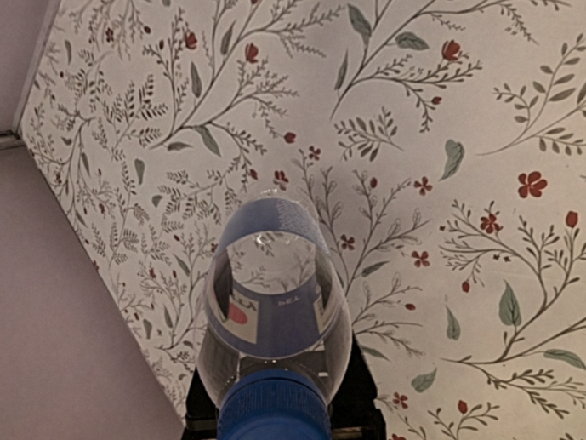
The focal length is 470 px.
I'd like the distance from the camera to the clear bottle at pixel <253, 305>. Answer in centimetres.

That's 15.0 centimetres.

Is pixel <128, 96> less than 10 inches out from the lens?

no

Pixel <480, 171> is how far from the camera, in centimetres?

About 29.3 centimetres.

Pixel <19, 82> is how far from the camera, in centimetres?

Around 65.6 centimetres.

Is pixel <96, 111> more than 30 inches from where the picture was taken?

no

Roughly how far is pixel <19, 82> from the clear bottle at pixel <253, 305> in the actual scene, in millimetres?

Somewhere around 659 millimetres.

